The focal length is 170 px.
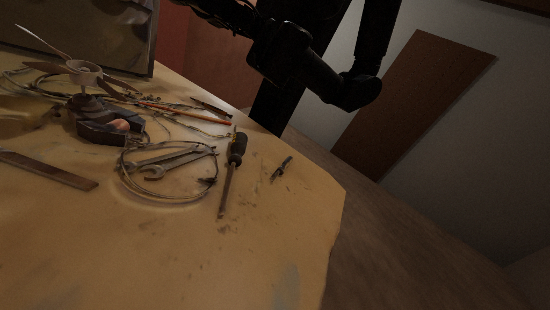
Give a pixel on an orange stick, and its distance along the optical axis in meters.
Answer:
[161,107], 0.318 meters

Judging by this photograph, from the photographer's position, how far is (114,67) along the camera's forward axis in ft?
1.183

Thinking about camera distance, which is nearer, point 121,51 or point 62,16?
point 62,16

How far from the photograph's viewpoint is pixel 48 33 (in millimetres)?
284

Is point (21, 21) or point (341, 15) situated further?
point (341, 15)

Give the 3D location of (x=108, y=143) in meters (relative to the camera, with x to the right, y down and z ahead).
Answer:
(-0.205, -0.014, 0.209)

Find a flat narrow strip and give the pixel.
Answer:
(48, 173)

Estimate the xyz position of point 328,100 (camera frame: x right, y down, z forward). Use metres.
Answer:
(0.156, -0.157, 0.495)

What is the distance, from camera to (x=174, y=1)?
0.397 meters

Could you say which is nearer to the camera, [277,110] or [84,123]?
[84,123]

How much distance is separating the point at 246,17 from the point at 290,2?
22.8cm

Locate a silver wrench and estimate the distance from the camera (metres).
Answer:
(132, 170), 0.190 metres

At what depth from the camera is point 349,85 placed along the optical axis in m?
0.465

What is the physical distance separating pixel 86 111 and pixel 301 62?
372 mm

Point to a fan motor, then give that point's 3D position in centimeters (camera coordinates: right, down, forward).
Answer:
[91, 124], at (-21.7, -3.6, 20.0)

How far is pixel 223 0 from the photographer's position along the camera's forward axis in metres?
0.331

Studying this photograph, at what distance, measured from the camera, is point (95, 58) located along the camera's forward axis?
13.14 inches

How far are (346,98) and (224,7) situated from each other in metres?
0.346

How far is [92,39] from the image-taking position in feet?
1.040

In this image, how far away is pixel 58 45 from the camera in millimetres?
297

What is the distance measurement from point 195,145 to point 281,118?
620 millimetres
